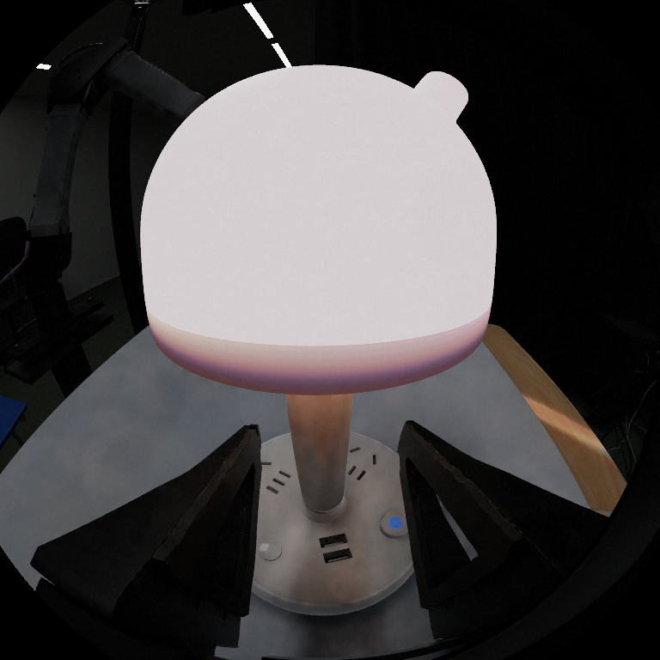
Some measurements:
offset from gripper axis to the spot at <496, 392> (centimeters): right: 17.9, down: 8.4
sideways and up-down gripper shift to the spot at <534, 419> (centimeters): right: 20.1, down: 8.7
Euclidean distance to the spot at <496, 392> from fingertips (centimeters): 23.2
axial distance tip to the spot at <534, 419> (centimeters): 7.3
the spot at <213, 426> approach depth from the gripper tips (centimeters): 8.8
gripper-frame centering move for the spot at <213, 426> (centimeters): left: 9.4, down: 8.2
